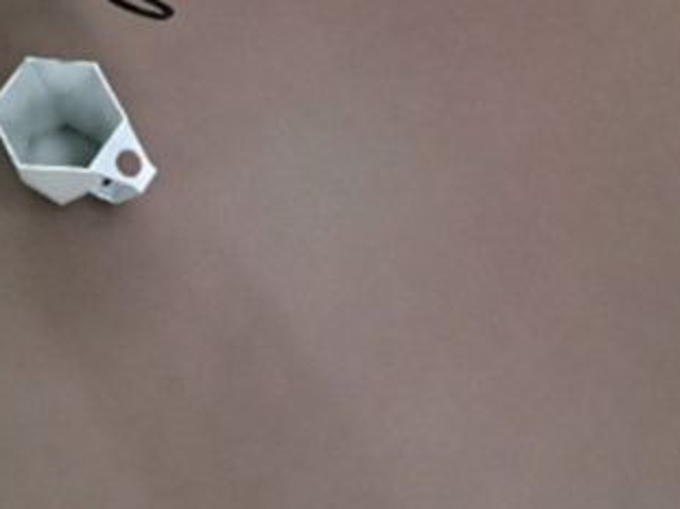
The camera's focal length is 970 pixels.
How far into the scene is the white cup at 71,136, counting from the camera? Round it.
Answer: 28 inches
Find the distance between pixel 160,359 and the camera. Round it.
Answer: 28 inches
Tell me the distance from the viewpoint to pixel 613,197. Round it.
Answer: 32 inches
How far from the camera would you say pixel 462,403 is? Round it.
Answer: 30 inches
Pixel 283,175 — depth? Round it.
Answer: 30 inches
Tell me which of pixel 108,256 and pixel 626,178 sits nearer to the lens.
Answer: pixel 108,256
